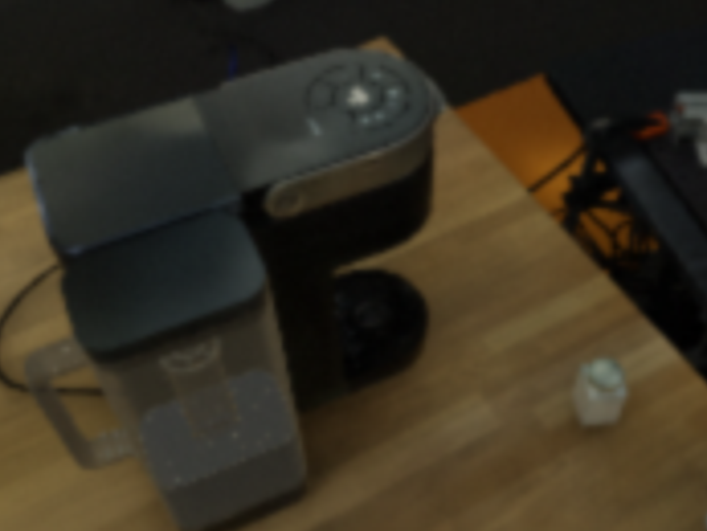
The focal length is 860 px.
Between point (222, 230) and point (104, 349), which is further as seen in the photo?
point (222, 230)

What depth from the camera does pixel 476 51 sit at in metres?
2.325

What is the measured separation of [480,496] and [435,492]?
0.040m

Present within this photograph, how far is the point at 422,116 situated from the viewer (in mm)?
622

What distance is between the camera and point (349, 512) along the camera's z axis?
29.86 inches

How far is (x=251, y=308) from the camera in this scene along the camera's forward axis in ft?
1.755

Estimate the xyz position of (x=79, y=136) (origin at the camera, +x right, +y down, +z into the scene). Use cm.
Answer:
(-19.5, -9.2, 62.4)

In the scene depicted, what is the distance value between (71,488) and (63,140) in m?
0.336

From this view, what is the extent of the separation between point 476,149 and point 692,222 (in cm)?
26.3

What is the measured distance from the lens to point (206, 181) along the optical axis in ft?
1.936

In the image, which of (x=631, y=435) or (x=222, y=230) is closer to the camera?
(x=222, y=230)

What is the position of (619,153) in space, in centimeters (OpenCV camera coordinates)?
(31.3, -13.2, 100.6)

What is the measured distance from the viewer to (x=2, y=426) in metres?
0.830

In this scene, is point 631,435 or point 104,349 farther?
point 631,435

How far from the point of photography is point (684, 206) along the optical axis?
94.8 centimetres

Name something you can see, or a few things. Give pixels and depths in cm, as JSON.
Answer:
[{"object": "dark grey lid", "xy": [120, 287], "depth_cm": 53.6}, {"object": "clear water tank", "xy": [198, 410], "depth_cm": 59.2}, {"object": "coffee machine", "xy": [369, 181], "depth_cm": 61.9}]

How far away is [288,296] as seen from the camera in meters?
0.678

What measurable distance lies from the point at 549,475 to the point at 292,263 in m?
0.316
